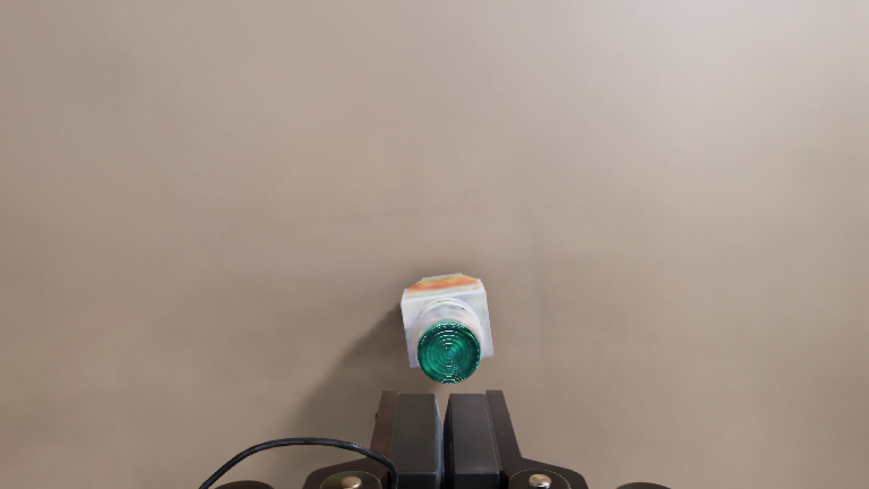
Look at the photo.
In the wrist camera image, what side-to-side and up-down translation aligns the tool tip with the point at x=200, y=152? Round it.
left: 12 cm / up: 8 cm

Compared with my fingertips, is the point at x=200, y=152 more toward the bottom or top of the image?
top

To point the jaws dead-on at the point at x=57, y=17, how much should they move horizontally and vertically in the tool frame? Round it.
left: 18 cm / up: 14 cm

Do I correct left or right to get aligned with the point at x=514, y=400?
right

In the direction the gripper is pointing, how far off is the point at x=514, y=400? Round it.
14 cm

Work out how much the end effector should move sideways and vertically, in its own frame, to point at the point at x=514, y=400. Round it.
right: 4 cm / down: 5 cm

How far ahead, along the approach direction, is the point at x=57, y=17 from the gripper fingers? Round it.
14 cm

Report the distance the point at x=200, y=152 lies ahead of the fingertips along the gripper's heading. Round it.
14 cm

